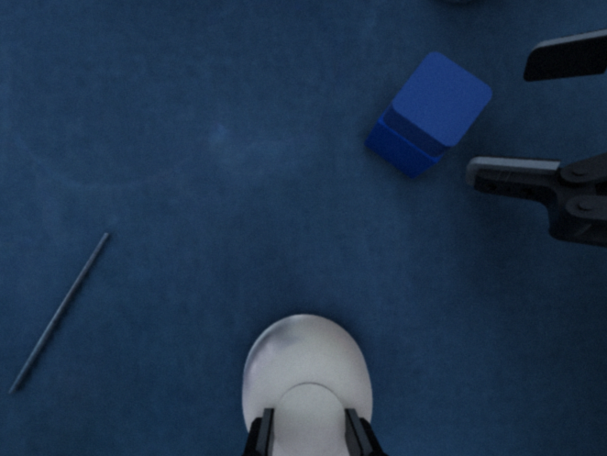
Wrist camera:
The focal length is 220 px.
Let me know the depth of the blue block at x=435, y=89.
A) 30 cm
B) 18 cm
B
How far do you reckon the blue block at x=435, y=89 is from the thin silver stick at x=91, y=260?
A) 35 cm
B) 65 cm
A
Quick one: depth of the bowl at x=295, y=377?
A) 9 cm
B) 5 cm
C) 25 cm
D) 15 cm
D
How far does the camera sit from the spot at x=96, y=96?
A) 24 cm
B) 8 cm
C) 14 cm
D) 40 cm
A
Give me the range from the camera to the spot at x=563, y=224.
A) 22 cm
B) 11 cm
B
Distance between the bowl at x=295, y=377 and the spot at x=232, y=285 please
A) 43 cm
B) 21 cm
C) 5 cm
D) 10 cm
D
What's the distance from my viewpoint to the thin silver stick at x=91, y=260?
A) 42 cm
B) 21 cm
B
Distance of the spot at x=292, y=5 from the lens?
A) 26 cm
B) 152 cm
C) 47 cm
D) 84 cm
A
